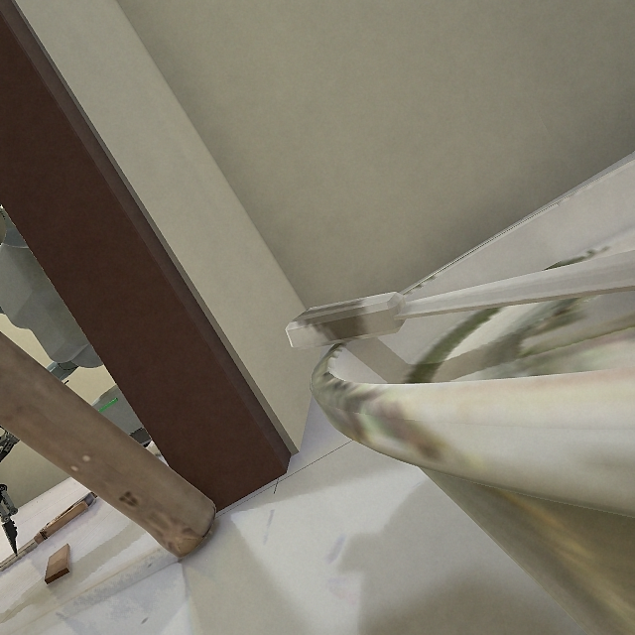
Operator: Do you think the short brown wood strip at (61, 565) or the hand saw at (51, 530) is closer to the camera?
Robot: The short brown wood strip.
Operator: what is distance of the long wooden pole at (121, 471) to the camera
Robot: Roughly 35.5 cm.
Operator: In this picture, how far from the camera is the surface at (370, 103)?
Robot: Roughly 148.6 cm.
Operator: At what distance from the camera does the surface at (613, 219) appear?
Robot: Roughly 19.7 cm.
Operator: The surface at (370, 491) vs the surface at (372, 185), which is nearer the lens?
Robot: The surface at (370, 491).
Operator: In this image, which is closer: the surface at (174, 216) or the surface at (536, 610)?
Robot: The surface at (536, 610).
Operator: Guess how far the surface at (307, 537) is from the lens.
Robot: Roughly 29.9 cm.
